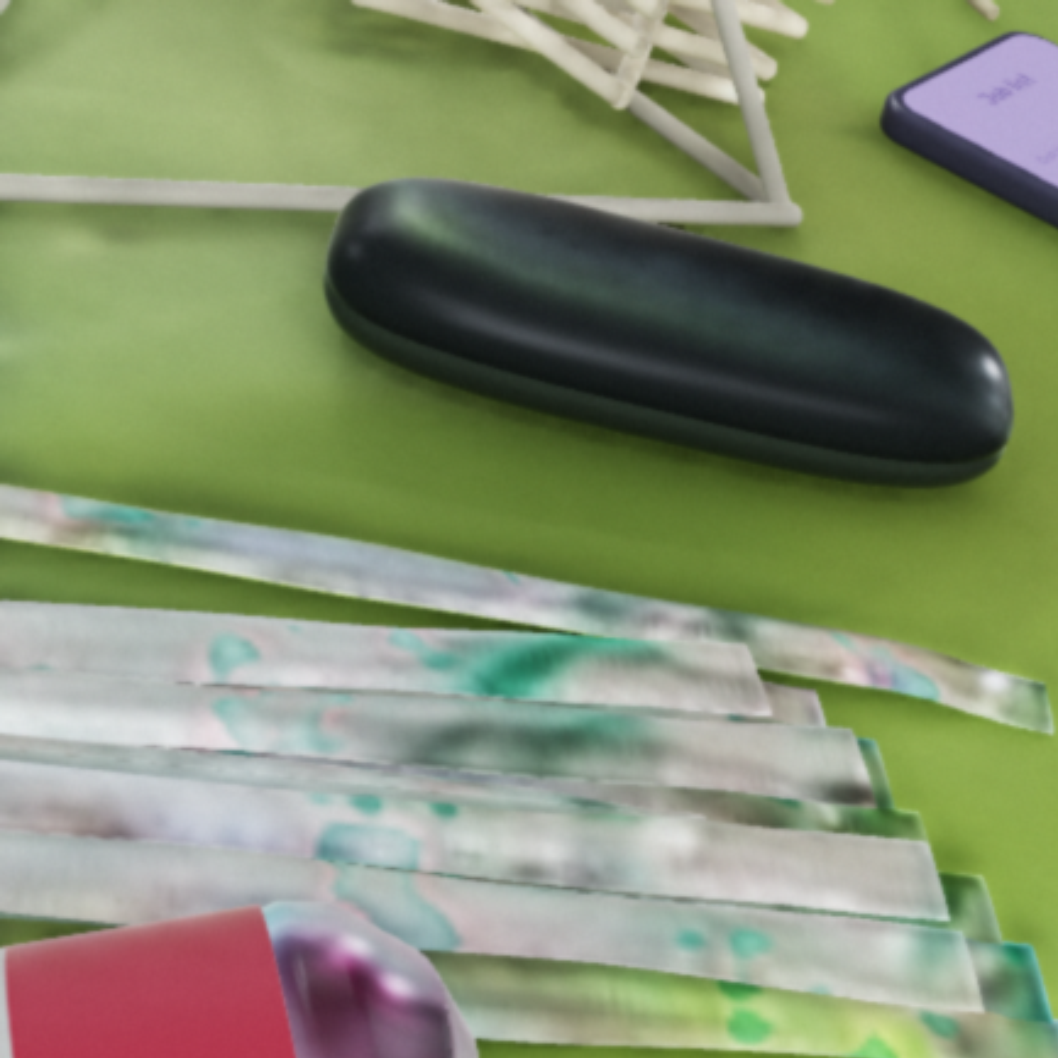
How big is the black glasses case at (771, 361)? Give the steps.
Physical span ≈ 12.8 cm
Opposite edges: (327, 251), (1013, 422)
Apparent span = √((1013 − 327)² + (422 − 251)²) = 707 px
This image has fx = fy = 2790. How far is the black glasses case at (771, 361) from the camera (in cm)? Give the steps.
Depth = focal length × physical span ÷ apparent span = 2790 × 12.8 ÷ 707 = 50.5 cm
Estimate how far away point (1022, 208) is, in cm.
62.7
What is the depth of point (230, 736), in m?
0.41
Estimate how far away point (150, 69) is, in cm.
57.0
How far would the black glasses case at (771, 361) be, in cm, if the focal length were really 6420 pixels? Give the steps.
Depth = focal length × physical span ÷ apparent span = 6420 × 12.8 ÷ 707 = 116.2 cm
